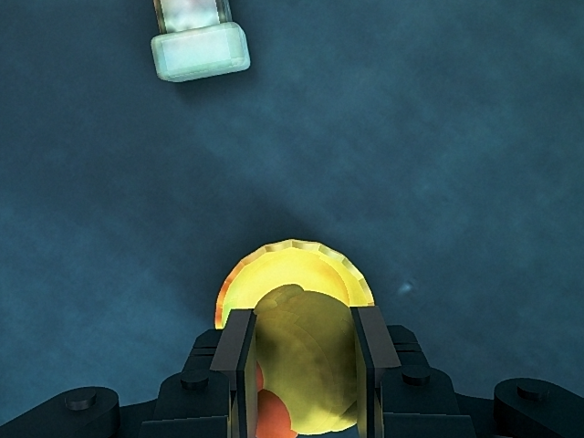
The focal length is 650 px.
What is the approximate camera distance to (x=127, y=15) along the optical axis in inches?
7.36

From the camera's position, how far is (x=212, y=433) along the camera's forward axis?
88 millimetres

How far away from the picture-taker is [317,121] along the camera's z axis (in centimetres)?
19.3

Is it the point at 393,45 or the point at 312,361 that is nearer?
the point at 312,361

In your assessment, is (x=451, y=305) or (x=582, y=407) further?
(x=451, y=305)

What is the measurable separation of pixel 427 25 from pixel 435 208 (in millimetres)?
54

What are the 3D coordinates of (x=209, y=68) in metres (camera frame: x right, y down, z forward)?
(-0.021, -0.039, 0.168)

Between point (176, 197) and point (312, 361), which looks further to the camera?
point (176, 197)

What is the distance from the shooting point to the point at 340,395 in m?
0.14

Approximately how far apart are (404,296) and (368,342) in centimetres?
7.4

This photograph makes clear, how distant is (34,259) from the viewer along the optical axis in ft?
0.66

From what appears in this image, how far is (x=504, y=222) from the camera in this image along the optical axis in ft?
0.65

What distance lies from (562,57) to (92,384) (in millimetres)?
175

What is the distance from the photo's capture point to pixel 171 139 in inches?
7.64

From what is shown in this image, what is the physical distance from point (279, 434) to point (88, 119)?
0.354ft

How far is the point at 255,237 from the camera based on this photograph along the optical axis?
0.656ft

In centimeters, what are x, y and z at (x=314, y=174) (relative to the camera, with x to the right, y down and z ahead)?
(0.7, -1.3, 19.6)
